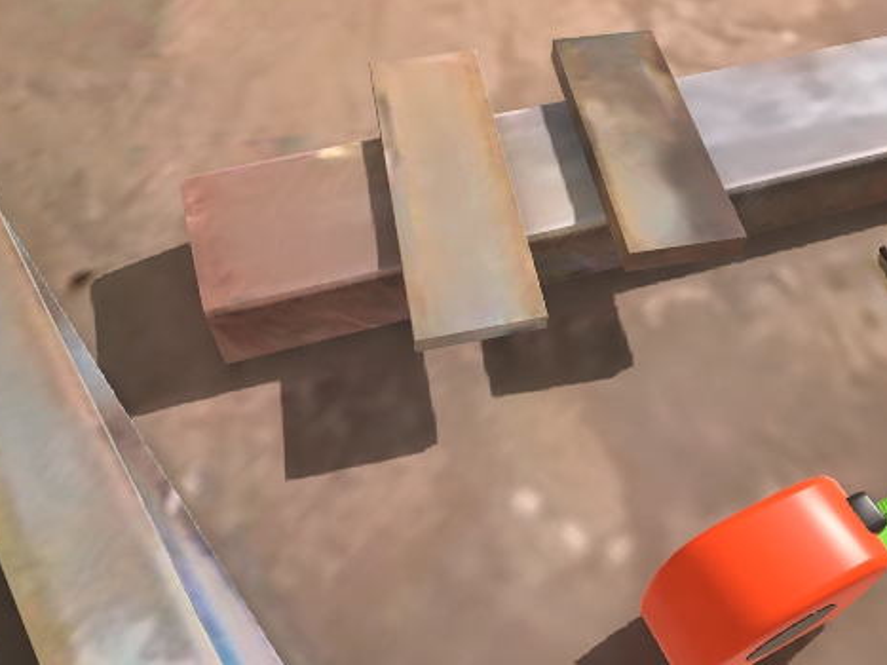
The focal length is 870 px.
The short flat offcut located at 485,263: how wide? Use inches.
=> about 2.0 inches
What's the depth of the short flat offcut located at 485,263 in this frame? Use inches.
=> about 13.5 inches
